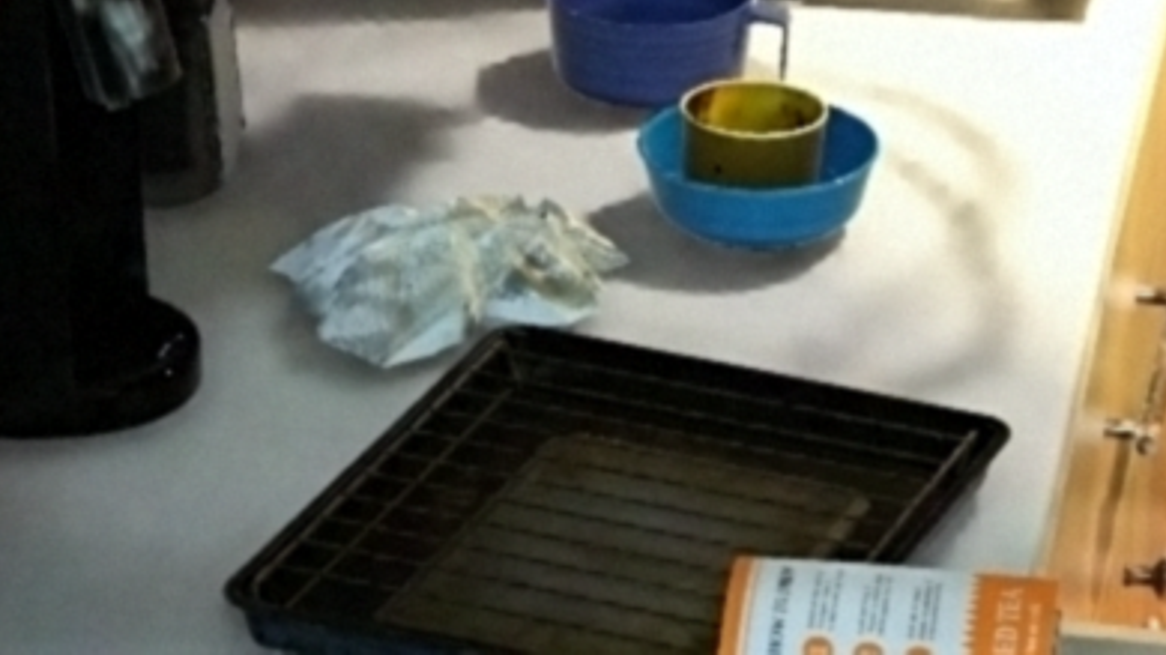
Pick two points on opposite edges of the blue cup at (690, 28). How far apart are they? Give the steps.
True size ≈ 12.3 cm
Edge pixels: (550, 28), (792, 28)
Apparent size = 792 − 550 = 242 px
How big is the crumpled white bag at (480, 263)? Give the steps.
True size ≈ 15.4 cm
Edge pixels: (290, 309), (598, 236)
Apparent size = √((598 − 290)² + (309 − 236)²) = 317 px
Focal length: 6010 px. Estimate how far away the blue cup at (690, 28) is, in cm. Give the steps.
Depth = focal length × true size / apparent size = 6010 × 12.3 / 242 = 305.5 cm
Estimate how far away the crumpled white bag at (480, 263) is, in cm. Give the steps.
Depth = focal length × true size / apparent size = 6010 × 15.4 / 317 = 292.0 cm
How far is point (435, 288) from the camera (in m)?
2.770
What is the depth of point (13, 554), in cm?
259.2
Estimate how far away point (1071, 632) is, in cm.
272.3
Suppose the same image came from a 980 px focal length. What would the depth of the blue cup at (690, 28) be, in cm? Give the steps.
Depth = focal length × true size / apparent size = 980 × 12.3 / 242 = 49.8 cm
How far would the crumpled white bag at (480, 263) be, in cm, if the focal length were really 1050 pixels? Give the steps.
Depth = focal length × true size / apparent size = 1050 × 15.4 / 317 = 51.0 cm
